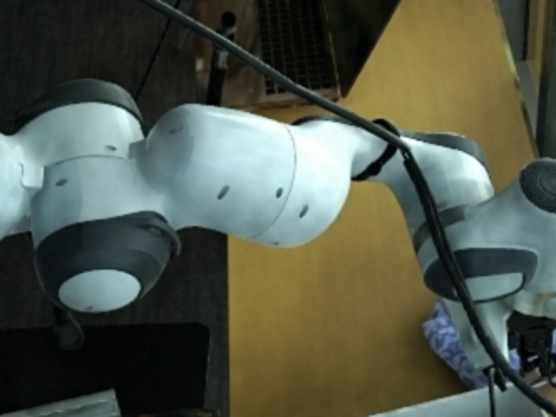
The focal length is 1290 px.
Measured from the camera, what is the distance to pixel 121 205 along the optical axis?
3.509ft

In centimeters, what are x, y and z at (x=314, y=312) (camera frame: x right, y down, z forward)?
(4.7, 13.6, 169.2)

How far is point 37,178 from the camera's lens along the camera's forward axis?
108.7cm

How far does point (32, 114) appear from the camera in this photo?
44.42 inches

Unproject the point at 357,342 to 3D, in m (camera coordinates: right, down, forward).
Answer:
(0.102, 0.171, 1.650)

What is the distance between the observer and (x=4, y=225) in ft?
3.54

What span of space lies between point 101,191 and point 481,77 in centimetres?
106.1

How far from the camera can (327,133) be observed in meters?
1.19

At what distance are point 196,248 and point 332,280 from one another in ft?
3.75

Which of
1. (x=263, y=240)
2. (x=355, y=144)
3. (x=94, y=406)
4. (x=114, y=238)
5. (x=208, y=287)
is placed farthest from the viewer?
(x=208, y=287)

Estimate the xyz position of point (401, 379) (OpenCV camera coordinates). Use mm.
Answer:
(153, 212, 1602)

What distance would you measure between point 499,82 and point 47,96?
1020mm

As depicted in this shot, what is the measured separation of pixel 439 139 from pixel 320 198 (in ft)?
0.78

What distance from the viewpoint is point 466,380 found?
1.57m

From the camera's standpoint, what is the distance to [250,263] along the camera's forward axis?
69.46 inches

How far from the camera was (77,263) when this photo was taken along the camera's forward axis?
1.05 metres

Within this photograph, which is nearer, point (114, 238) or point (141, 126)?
point (114, 238)

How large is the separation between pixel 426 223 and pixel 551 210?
126 millimetres

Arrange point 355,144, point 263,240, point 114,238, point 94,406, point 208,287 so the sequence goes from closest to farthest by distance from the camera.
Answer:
1. point 114,238
2. point 263,240
3. point 355,144
4. point 94,406
5. point 208,287

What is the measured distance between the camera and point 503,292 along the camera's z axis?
4.218 ft

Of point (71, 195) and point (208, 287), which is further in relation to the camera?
point (208, 287)

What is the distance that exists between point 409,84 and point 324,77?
0.13 meters
